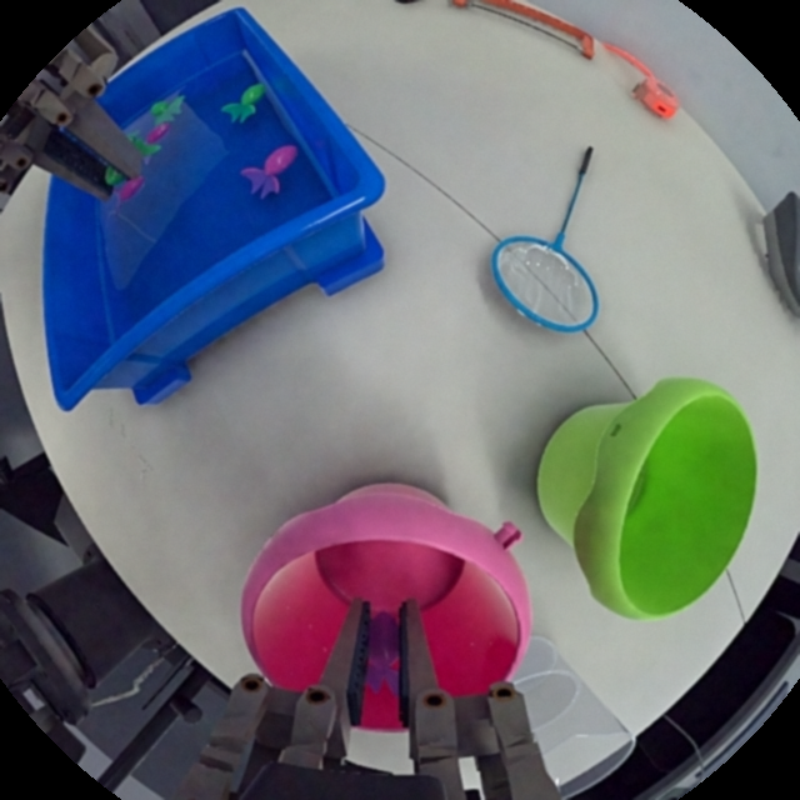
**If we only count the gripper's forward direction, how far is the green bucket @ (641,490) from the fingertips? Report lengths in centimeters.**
Approximately 7.2 cm

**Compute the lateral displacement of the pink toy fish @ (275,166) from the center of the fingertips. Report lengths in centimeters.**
Left: 6.9 cm

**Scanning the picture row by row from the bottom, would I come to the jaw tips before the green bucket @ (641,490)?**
Yes

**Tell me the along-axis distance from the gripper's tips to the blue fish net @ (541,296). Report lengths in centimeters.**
Approximately 6.7 cm

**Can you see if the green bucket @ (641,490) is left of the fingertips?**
No

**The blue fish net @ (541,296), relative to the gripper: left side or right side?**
Right

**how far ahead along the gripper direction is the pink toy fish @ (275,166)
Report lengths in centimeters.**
Approximately 3.6 cm

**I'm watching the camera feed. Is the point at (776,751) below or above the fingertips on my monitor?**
Below

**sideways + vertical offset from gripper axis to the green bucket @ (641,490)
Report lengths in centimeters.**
Right: 18.1 cm, then up: 2.8 cm

